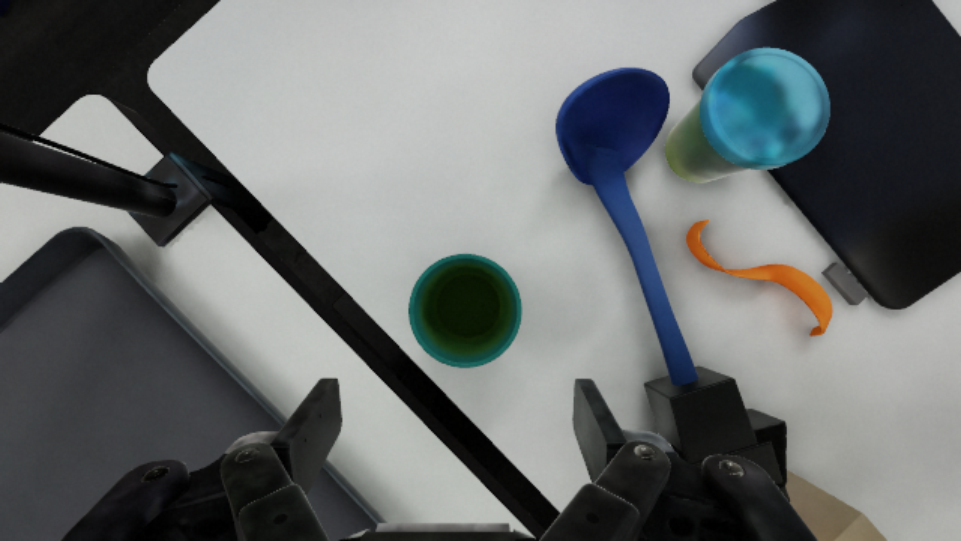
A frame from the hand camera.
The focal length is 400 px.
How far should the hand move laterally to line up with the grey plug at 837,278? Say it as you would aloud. right: two hundred eighty-one millimetres
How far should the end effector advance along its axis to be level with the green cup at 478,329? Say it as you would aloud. one hundred forty-two millimetres
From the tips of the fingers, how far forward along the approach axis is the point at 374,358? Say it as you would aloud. one hundred forty-nine millimetres
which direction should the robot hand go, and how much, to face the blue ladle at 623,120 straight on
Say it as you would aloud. right: one hundred fourteen millimetres; up: one hundred sixteen millimetres
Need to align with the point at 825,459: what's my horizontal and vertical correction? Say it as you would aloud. right: two hundred seventy-one millimetres; down: one hundred thirty-one millimetres
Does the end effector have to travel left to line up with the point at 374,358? yes
